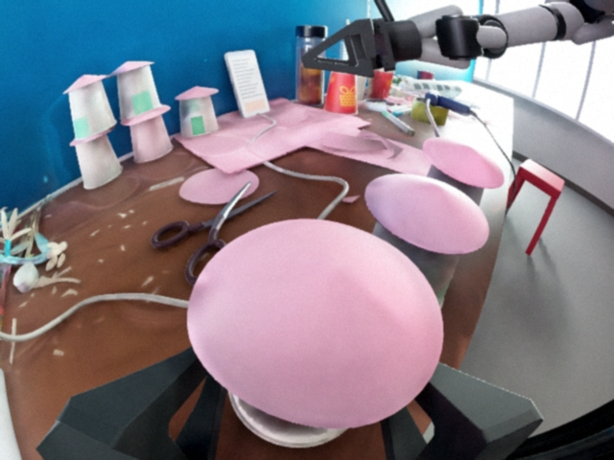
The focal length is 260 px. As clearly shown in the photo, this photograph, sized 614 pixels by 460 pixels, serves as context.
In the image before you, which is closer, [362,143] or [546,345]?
[362,143]

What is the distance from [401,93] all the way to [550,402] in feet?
4.483

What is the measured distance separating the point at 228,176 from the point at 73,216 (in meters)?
0.217

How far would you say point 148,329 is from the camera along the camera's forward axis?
0.490 feet

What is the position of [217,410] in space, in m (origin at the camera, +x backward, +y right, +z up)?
(-0.080, -0.034, -0.068)

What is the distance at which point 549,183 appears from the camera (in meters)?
1.012

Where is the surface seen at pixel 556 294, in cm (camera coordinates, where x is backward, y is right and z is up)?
(-98.3, 140.3, -36.4)

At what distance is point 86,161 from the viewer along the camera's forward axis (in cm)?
27.1

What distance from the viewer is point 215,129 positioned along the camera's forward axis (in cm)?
41.7

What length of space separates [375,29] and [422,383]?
0.308 m

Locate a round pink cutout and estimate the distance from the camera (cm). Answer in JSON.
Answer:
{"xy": [216, 185], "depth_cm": 28.4}

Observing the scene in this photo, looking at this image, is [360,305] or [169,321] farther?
[169,321]

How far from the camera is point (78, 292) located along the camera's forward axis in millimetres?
163

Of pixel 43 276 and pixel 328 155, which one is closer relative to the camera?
pixel 43 276

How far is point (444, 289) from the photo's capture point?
0.476ft

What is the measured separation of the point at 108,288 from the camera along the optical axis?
171 mm

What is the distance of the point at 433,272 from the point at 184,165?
0.331 metres

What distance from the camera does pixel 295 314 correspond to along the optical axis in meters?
0.059
